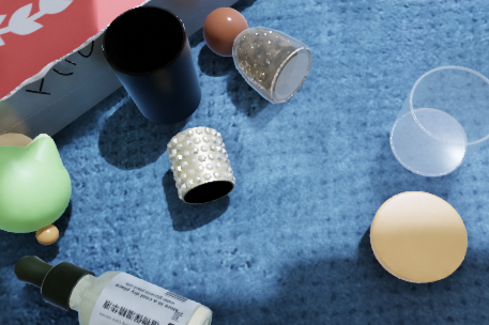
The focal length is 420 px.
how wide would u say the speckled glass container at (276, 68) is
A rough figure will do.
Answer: Approx. 0.04 m.
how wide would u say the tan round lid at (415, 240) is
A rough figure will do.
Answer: Approx. 0.04 m.
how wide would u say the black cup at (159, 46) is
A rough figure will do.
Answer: Approx. 0.03 m.
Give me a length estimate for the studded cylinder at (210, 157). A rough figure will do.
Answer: Approx. 0.04 m.
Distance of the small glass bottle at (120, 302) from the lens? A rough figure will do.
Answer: Approx. 0.16 m.
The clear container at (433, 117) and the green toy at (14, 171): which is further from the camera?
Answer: The clear container.
